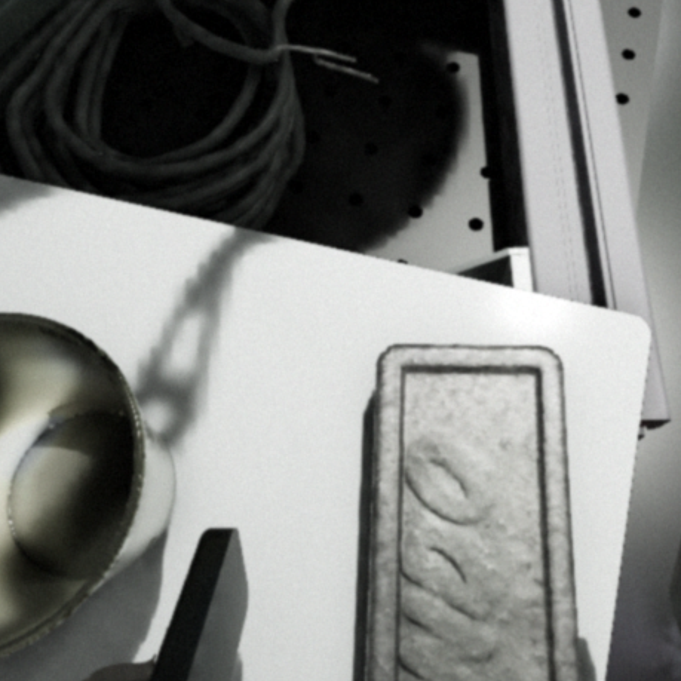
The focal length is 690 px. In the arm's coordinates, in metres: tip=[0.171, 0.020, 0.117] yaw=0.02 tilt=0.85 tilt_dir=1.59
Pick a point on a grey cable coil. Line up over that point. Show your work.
Grey cable coil: pixel (83, 74)
Going straight down, the gripper lands at: (450, 522)
Offset right in the image ≈ -0.148 m
Offset up in the image ≈ 0.184 m
Image right, in the arm's axes = (cos(yaw), sin(yaw)) = (cos(0.02), sin(0.02)) = (1.000, 0.020)
Image up, in the arm's axes = (-sin(yaw), cos(yaw)) = (-0.020, 1.000)
Move = offset right * image right + offset up * image up = -0.148 * (1.000, 0.020) + 0.184 * (-0.020, 1.000) = (-0.152, 0.181) m
Target = tip + move = (0.171, 0.020) + (-0.152, 0.181) = (0.019, 0.201) m
Distance to move = sqrt((-0.152)^2 + 0.181^2) = 0.236 m
Already lined up (within 0.02 m)? 0.236 >= 0.02, so no
